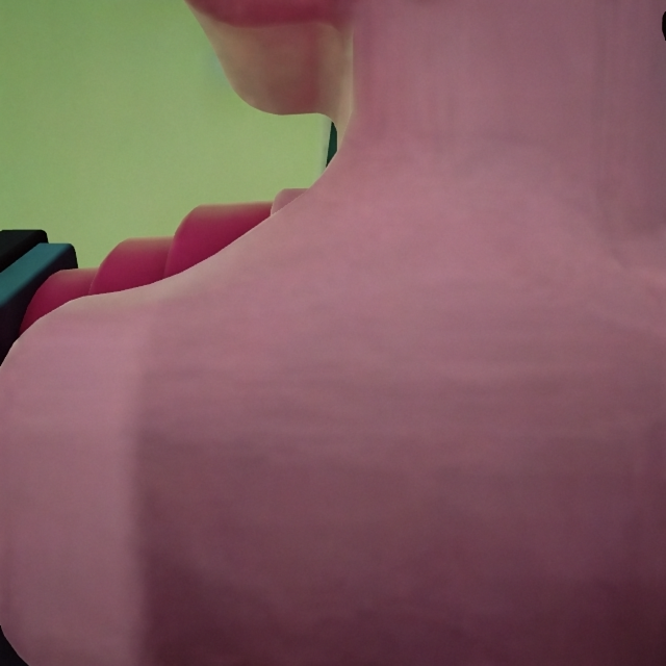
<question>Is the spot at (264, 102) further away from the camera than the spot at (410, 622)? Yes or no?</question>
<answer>yes</answer>
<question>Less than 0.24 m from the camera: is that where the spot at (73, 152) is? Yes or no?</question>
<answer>yes</answer>
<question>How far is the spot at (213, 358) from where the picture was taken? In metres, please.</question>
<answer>roughly 0.029 m</answer>
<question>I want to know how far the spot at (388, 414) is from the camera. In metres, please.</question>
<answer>roughly 0.028 m</answer>
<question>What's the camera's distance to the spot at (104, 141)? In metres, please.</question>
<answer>roughly 0.152 m</answer>
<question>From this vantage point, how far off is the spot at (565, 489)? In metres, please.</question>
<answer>roughly 0.028 m</answer>
